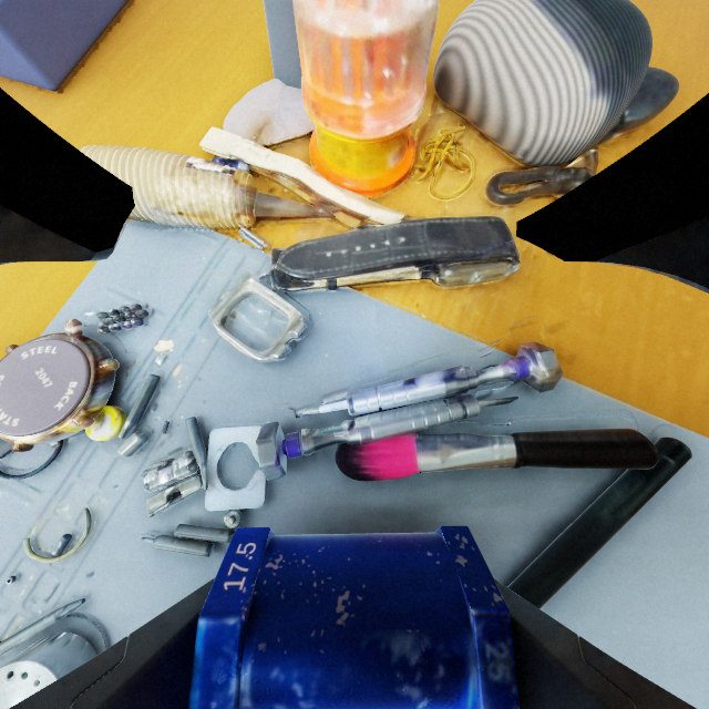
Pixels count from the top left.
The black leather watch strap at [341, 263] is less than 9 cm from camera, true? No
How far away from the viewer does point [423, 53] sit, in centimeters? The depth is 10.0 cm.
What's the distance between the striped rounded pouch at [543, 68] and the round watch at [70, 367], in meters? Straight line: 0.243 m.
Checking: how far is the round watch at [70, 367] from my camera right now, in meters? Its depth is about 0.109 m.
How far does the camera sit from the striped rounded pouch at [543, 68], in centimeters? About 12.5 cm.
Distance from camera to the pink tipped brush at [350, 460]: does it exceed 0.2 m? No
